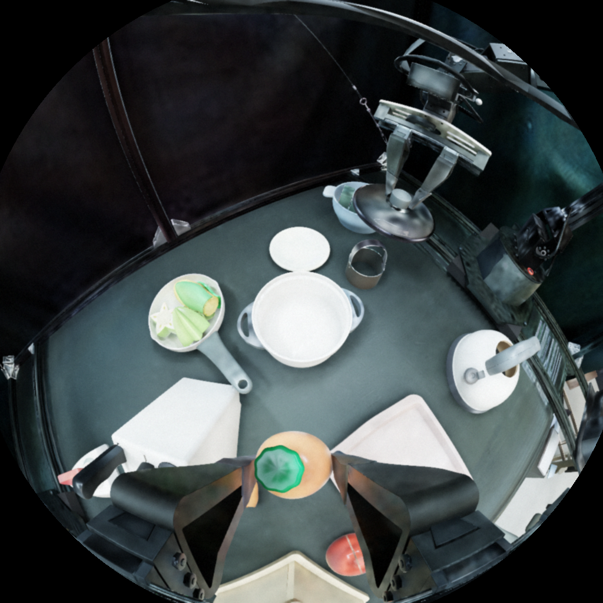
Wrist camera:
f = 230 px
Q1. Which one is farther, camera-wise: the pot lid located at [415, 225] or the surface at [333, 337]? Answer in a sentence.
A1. The surface at [333, 337] is farther.

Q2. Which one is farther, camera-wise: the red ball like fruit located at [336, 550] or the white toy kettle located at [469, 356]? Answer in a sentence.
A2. The white toy kettle is farther.

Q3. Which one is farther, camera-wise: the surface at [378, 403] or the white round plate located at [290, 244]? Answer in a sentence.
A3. The white round plate located at [290, 244] is farther.

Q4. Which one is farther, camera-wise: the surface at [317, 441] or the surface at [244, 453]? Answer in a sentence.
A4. The surface at [244, 453] is farther.

